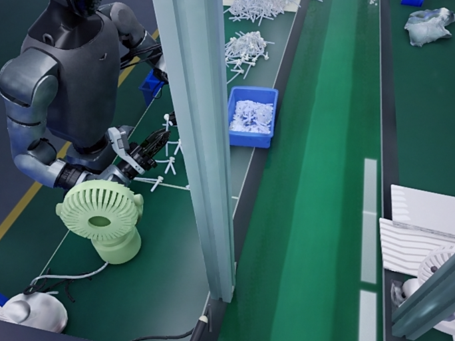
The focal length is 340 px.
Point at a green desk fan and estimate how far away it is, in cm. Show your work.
Position in the image: (107, 217)
Endpoints: (88, 238), (130, 191)
Size in pixels = √((130 - 88)² + (238 - 191)²) = 63 px
Actual size ≈ 12.7 cm
Distance = focal length × actual size / size in pixels = 340 × 12.7 / 63 = 68.5 cm
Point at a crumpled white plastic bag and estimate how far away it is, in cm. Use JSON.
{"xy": [418, 27], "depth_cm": 128.9}
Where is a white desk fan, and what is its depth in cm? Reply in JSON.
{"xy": [52, 320], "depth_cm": 63.2}
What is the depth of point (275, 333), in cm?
65.1
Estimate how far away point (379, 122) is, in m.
1.02
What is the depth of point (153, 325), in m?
0.66
